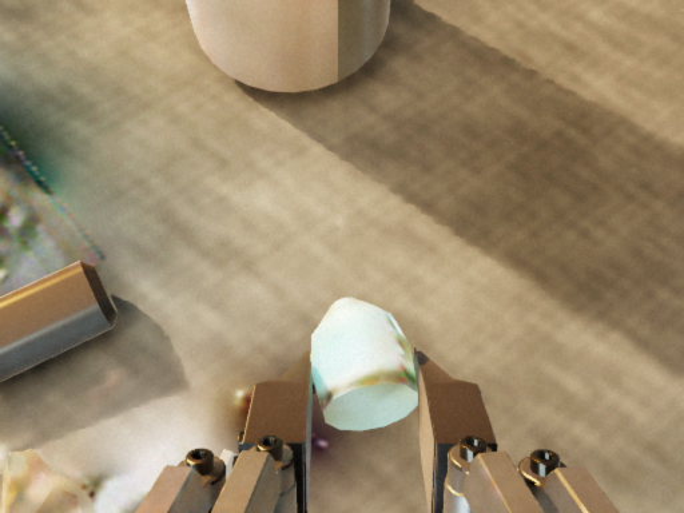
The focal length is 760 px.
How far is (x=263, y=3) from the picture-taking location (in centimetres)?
22.3

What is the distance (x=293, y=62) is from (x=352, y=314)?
0.097 m

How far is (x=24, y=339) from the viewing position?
0.215m

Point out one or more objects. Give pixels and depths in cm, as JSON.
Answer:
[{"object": "pale blue cylinder", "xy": [358, 378], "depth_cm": 18.3}]

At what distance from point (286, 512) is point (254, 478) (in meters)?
0.023

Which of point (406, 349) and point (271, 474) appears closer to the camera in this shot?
point (271, 474)

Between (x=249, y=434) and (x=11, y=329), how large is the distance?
9.8 cm

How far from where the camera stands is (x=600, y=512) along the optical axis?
0.119 meters

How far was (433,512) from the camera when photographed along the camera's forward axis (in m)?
0.158

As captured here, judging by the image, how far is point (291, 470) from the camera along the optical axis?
0.145 metres

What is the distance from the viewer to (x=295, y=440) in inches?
6.02

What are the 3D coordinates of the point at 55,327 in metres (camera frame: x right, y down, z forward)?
(-0.082, 0.020, 0.217)

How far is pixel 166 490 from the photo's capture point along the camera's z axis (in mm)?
124

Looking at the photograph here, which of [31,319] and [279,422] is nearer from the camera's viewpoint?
[279,422]

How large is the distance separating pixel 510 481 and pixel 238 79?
0.602ft

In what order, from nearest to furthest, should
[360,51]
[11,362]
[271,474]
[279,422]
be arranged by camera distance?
[271,474]
[279,422]
[11,362]
[360,51]

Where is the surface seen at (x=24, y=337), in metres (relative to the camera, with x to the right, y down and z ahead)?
(-0.090, 0.023, 0.215)

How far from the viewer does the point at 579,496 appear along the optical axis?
12.2cm
